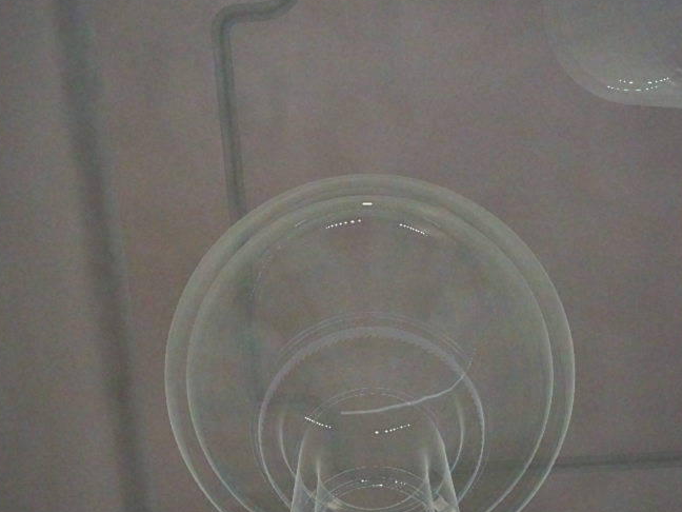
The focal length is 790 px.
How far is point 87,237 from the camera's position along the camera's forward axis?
183mm

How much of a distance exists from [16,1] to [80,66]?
2.4 cm

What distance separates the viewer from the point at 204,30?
17.6cm

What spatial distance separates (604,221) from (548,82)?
0.035 metres

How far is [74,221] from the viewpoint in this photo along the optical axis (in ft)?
0.580

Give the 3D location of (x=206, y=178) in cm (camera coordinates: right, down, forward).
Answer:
(-3.1, -1.8, 18.3)

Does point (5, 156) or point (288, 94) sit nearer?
point (5, 156)

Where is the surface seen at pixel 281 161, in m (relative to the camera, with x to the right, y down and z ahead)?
(-0.014, -0.022, 0.183)

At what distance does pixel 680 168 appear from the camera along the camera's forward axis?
0.181 m

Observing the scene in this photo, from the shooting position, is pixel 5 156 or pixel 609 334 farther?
pixel 609 334

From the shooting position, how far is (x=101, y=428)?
18.6 centimetres

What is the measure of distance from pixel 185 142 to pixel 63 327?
0.049 metres

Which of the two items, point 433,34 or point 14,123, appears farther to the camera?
point 433,34

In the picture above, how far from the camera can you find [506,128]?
0.591 ft

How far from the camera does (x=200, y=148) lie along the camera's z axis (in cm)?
18.1

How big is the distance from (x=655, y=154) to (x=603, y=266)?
2.8cm

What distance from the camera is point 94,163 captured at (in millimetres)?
182
